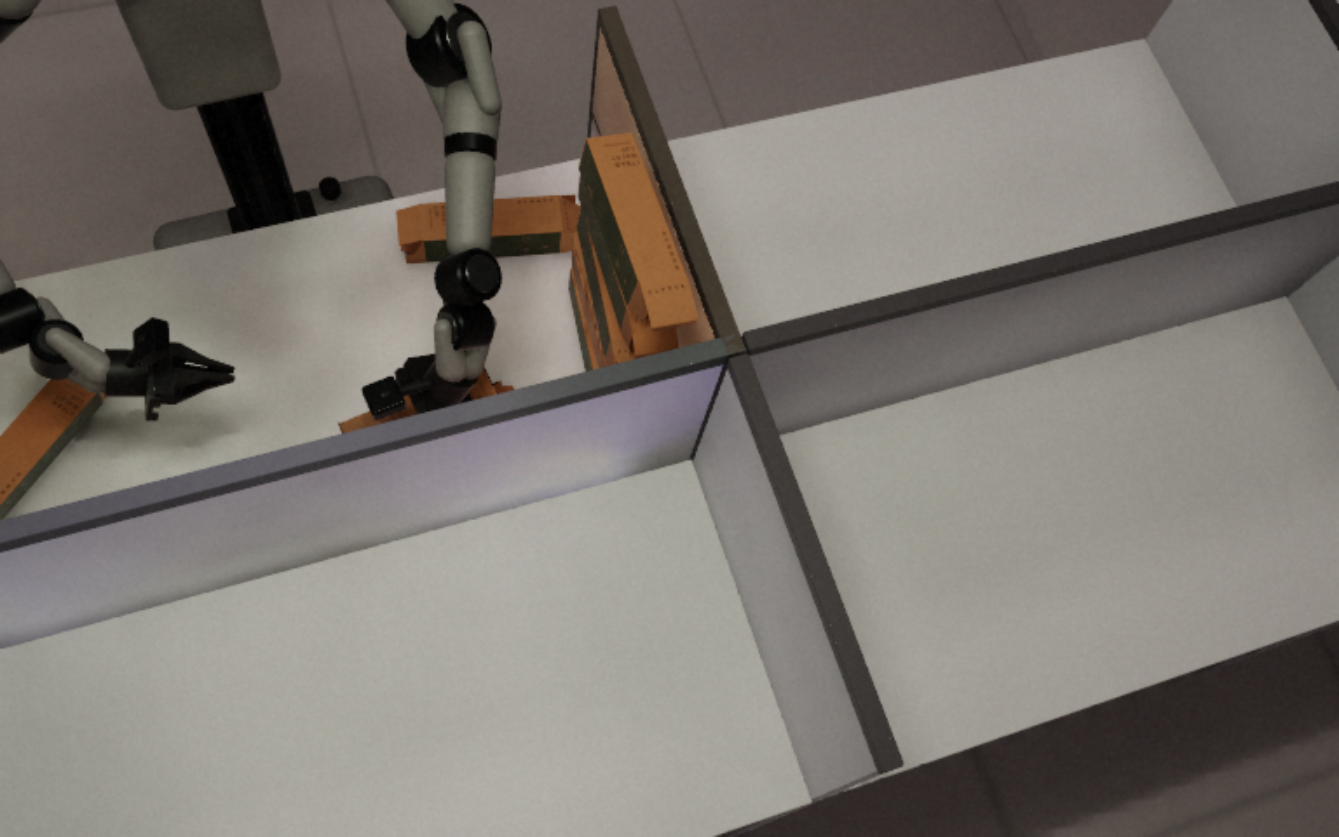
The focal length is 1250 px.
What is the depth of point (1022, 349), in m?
1.83
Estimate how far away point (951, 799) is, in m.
2.38
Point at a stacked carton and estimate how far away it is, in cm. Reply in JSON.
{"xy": [649, 292], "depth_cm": 144.3}
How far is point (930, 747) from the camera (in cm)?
167.4
